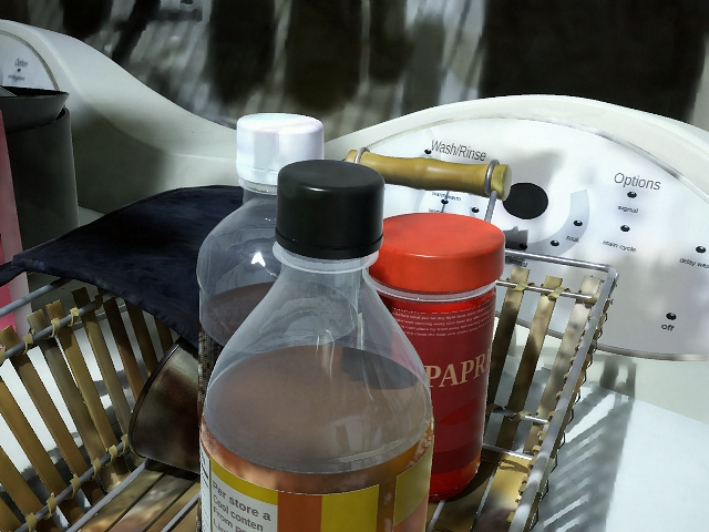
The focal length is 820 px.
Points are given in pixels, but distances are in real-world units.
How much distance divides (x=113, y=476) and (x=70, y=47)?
65.1 cm

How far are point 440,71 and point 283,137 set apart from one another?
71.2cm

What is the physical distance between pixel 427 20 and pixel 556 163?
452 mm

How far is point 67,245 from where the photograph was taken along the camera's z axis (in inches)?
15.64

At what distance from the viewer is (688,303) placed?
485 mm

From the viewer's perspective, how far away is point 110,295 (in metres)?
0.42

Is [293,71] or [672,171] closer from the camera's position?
[672,171]

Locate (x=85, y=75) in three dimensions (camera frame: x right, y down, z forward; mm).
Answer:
(-287, -203, 873)

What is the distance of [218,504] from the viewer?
0.23 metres

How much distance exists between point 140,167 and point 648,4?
520mm

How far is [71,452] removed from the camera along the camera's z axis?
0.38 metres

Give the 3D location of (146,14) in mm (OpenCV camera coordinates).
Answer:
(-303, -366, 1189)

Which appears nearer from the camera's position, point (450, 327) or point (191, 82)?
point (450, 327)

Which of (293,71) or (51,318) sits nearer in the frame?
(51,318)

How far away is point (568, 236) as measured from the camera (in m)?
0.53

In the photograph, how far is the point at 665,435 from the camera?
1.506 feet

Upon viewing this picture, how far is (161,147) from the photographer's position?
0.78 metres
